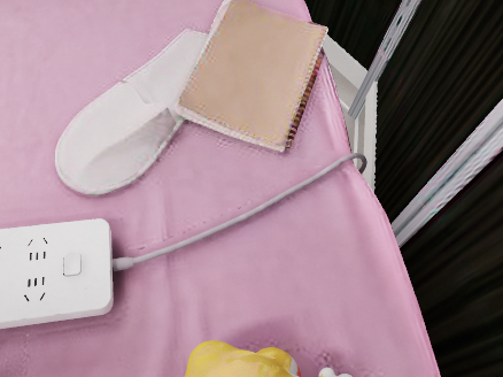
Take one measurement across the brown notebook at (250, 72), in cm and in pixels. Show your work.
Real size ~ 15.5 cm
Edges: (199, 54), (311, 93)
Size in the image = sqrt((311 - 199)**2 + (93 - 54)**2) = 119 px
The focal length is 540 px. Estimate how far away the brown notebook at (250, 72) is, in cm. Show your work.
Depth = focal length * real size / size in the image = 540 * 15.5 / 119 = 70.3 cm
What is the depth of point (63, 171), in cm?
59.7
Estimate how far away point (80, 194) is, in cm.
59.1
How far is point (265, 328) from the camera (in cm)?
53.6
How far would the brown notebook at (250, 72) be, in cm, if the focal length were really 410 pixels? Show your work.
Depth = focal length * real size / size in the image = 410 * 15.5 / 119 = 53.4 cm
